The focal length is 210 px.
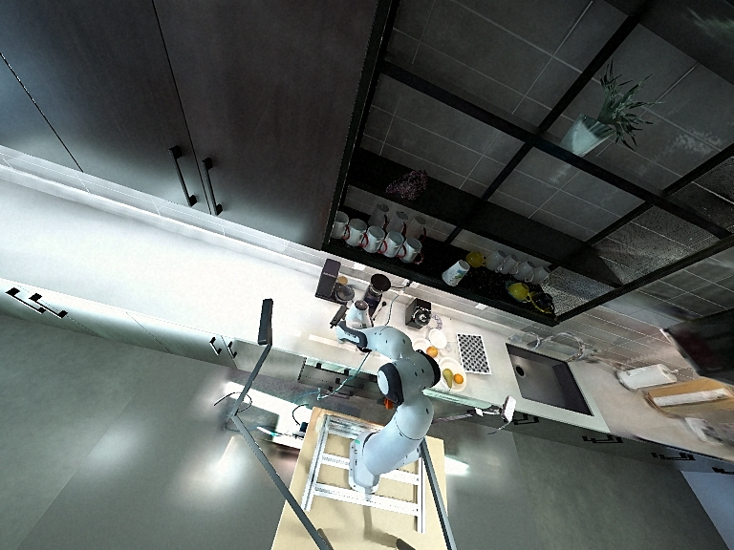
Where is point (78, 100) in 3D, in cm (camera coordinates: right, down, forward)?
(-87.7, -53.1, 64.9)

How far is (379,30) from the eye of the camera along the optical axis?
465mm

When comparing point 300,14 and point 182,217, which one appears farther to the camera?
point 182,217

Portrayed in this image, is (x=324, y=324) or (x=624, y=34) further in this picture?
(x=324, y=324)

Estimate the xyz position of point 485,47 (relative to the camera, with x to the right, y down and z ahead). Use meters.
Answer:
(0.375, -0.725, 0.679)

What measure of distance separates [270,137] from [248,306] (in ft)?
3.35

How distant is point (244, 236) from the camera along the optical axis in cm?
144.2

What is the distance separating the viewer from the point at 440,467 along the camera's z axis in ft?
3.68

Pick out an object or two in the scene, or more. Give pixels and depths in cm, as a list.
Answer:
- cupboard door [203, 340]: 133.9 cm
- cup [459, 268]: 98.2 cm

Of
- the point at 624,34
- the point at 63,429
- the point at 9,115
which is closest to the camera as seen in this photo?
the point at 624,34

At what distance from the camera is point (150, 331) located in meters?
1.35

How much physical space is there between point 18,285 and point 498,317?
2.94 metres

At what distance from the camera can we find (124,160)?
0.78 meters

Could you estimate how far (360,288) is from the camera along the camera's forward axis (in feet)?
5.49

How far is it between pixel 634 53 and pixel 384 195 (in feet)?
2.79

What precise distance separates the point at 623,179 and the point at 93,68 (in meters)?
1.54

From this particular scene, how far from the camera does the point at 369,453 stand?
2.423 feet

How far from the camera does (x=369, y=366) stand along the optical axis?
1350 millimetres
